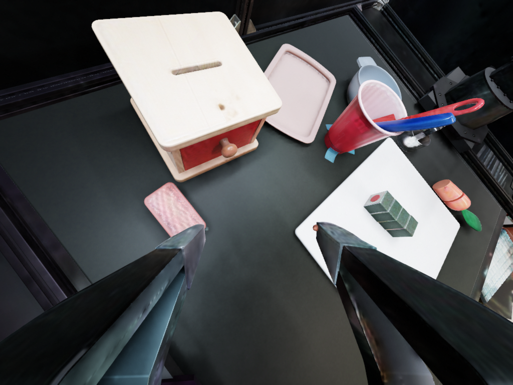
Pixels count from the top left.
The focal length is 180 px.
Question: What depth does the camera see the pink tray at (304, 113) at (centimetres)? Number only.
Answer: 36.9

Question: How far does the red cup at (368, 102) sit to either side of the jaws (centimetres)? Number only. Use signs: + is right.
Answer: 19.9

Question: how far the surface at (26, 21) from gripper fingers
I need it in centimetres. Number only.
Answer: 32.6

